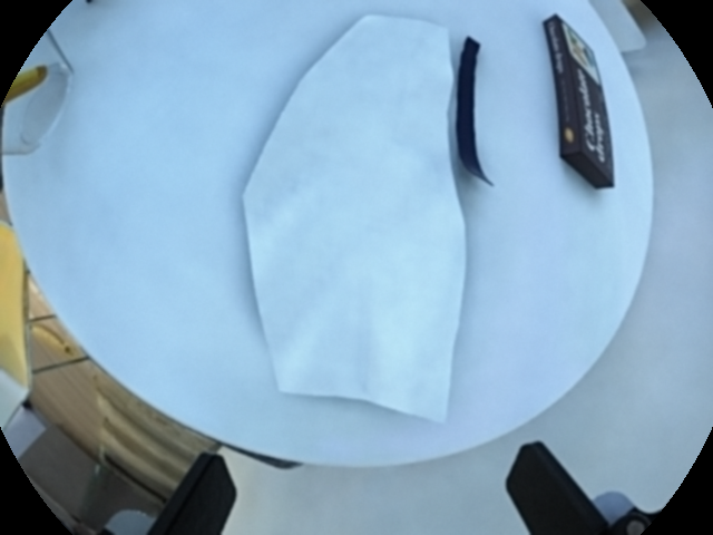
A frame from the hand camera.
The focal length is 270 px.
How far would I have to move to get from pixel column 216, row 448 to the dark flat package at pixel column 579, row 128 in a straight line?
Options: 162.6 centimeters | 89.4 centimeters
162.6 centimeters
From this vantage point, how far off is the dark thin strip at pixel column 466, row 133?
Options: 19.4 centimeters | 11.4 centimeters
11.4 centimeters
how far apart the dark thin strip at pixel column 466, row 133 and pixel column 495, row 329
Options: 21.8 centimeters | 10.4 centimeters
10.4 centimeters
